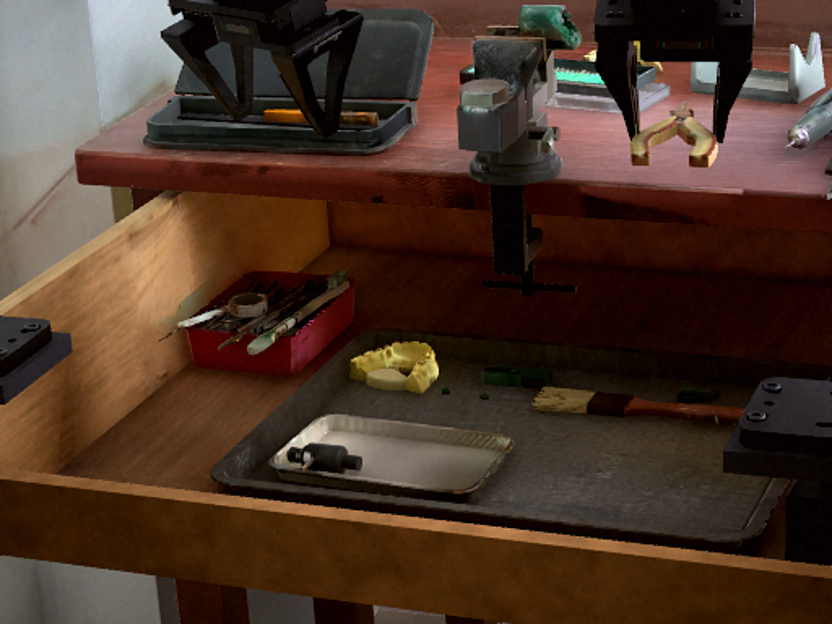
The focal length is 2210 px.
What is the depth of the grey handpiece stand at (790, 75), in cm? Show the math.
Actual span ~ 6.4 cm
Edge pixels: (752, 99), (822, 57)
Apparent span = sqrt((822 - 752)**2 + (99 - 57)**2) = 82 px
Depth = focal length * actual span / apparent span = 2210 * 6.4 / 82 = 172.5 cm
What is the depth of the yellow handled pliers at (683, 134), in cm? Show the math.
Actual span ~ 5.1 cm
Edge pixels: (635, 134), (713, 134)
Apparent span = 713 - 635 = 78 px
Depth = focal length * actual span / apparent span = 2210 * 5.1 / 78 = 144.5 cm
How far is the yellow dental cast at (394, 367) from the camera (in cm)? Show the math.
Actual span ~ 6.5 cm
Edge pixels: (351, 367), (438, 367)
Apparent span = 438 - 351 = 87 px
Depth = focal length * actual span / apparent span = 2210 * 6.5 / 87 = 165.1 cm
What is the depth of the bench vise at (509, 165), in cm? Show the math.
Actual span ~ 6.6 cm
Edge pixels: (469, 169), (562, 160)
Apparent span = sqrt((562 - 469)**2 + (169 - 160)**2) = 93 px
Depth = focal length * actual span / apparent span = 2210 * 6.6 / 93 = 156.8 cm
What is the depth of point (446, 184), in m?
1.59
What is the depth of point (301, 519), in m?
1.36
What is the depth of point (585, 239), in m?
1.87
